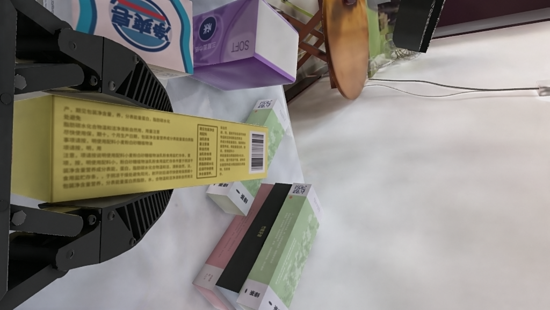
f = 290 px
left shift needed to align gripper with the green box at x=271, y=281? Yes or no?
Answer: no
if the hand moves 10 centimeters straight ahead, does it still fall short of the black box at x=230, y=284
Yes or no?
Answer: yes
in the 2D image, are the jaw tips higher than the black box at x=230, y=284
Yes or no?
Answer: yes
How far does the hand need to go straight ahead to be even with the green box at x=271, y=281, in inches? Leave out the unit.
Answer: 7
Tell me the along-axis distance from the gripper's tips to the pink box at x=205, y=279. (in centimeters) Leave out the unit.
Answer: 19
